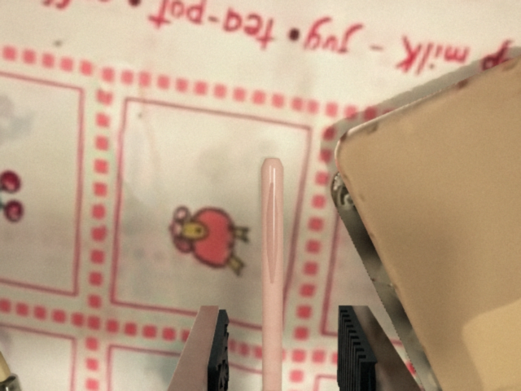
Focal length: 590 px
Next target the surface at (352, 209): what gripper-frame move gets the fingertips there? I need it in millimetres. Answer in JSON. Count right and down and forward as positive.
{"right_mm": 23, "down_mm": -38, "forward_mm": 20}
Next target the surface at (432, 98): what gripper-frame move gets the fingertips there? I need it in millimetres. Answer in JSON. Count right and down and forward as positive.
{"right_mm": 46, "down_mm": -73, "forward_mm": 16}
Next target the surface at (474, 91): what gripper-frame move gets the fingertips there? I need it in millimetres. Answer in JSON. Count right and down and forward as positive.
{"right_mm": 60, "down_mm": -76, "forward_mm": 19}
